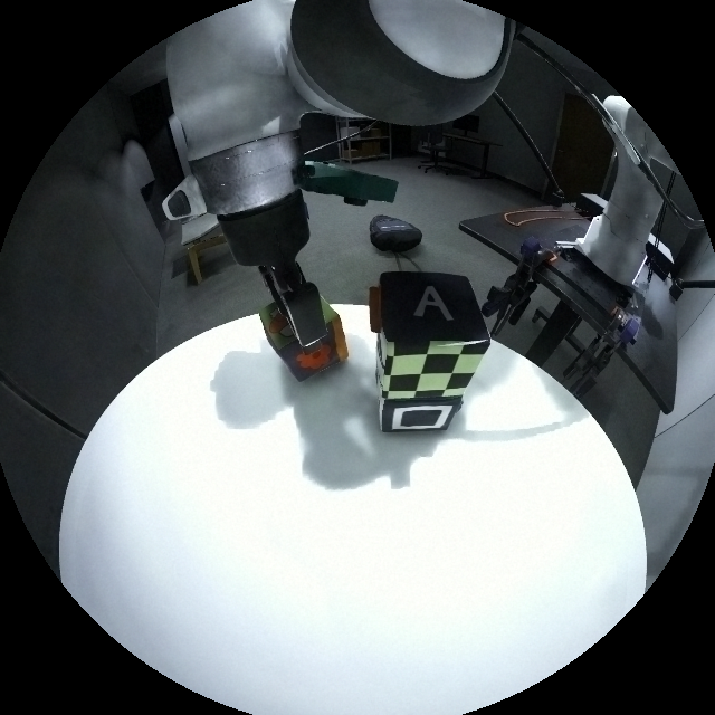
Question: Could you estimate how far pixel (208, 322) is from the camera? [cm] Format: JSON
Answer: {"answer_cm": 150.2}

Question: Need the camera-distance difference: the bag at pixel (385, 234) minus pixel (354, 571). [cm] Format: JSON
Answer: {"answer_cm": 147.2}

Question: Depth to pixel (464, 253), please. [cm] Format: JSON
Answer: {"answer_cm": 180.6}

